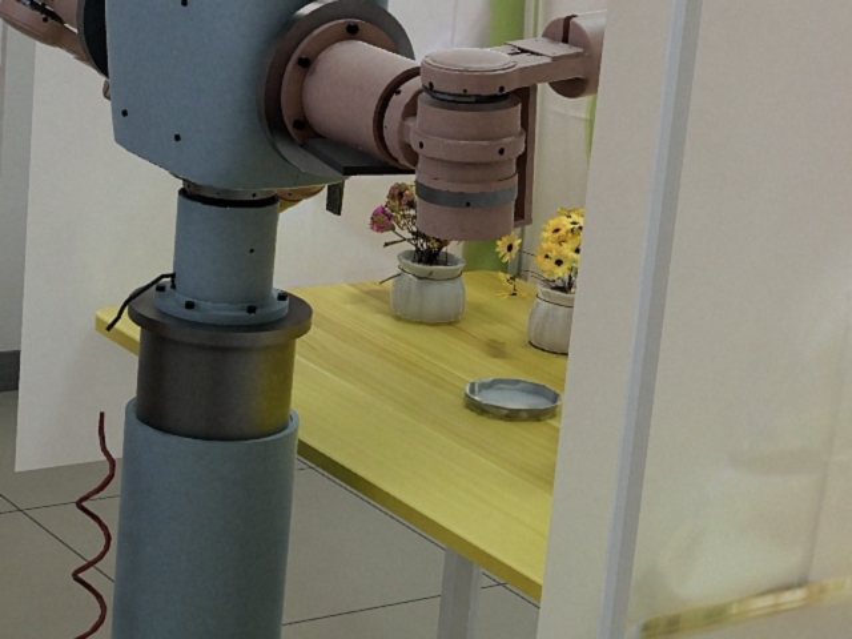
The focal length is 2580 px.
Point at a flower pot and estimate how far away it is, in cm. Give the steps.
Pixel: (439, 294)
Opposite edges: (400, 184), (438, 321)
Size in pixels = sqrt((438 - 400)**2 + (321 - 184)**2) = 142 px
Actual size ~ 18.2 cm
Distance = focal length * actual size / size in pixels = 2580 * 18.2 / 142 = 330.7 cm
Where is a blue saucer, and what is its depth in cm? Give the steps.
Pixel: (523, 394)
Opposite edges: (464, 392), (560, 404)
Size in pixels = sqrt((560 - 464)**2 + (404 - 392)**2) = 97 px
Actual size ~ 10.8 cm
Distance = focal length * actual size / size in pixels = 2580 * 10.8 / 97 = 287.3 cm
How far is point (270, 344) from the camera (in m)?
2.516
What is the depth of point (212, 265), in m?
2.518
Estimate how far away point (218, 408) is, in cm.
253.0
